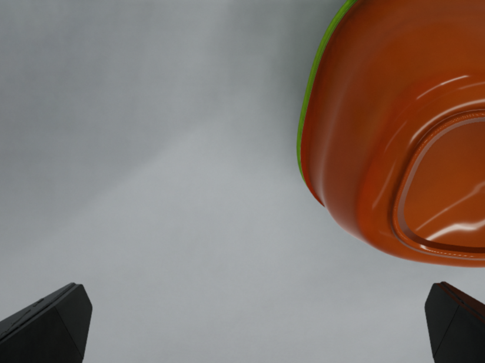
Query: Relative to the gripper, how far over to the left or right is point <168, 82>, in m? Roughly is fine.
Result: It comes to 0.04 meters left.
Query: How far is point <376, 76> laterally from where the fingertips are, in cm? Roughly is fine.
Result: Roughly 3 centimeters right for point <376, 76>.
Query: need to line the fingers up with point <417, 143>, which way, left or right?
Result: Right for point <417, 143>.
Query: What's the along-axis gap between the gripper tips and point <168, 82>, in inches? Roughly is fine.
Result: Approximately 4 inches.
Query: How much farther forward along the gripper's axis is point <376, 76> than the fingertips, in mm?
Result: 51 millimeters from the fingertips.
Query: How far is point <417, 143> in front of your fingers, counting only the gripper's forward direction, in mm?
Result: About 35 millimeters, forward only.
